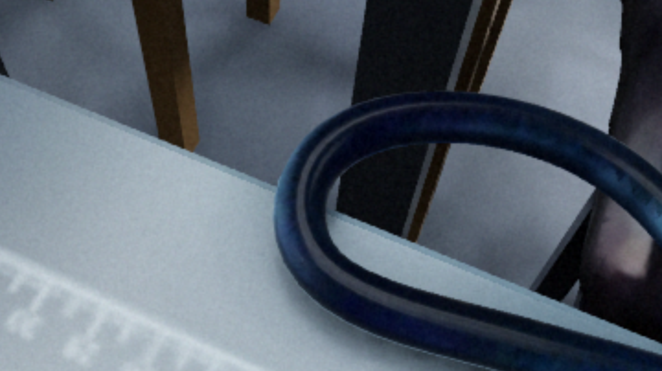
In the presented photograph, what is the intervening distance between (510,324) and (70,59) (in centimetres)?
96.9

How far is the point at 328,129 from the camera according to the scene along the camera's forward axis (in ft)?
0.47

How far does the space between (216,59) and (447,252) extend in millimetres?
355

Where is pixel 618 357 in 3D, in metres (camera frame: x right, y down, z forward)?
(0.042, 0.025, 0.129)

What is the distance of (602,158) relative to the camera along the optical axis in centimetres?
14.8

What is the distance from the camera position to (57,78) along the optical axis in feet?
3.33

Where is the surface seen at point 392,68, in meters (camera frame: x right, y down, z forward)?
(0.027, -0.052, 0.393)

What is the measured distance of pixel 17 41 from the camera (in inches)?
40.76

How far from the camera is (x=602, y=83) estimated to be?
1058 mm

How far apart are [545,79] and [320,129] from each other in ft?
3.13

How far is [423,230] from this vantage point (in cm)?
94.7

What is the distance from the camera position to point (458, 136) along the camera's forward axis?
0.15m

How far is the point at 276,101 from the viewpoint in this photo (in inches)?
40.00

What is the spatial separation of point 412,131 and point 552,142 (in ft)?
0.08

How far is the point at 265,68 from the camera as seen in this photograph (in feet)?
3.40

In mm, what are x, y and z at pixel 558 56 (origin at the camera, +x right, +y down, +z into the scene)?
(277, -158, 1074)
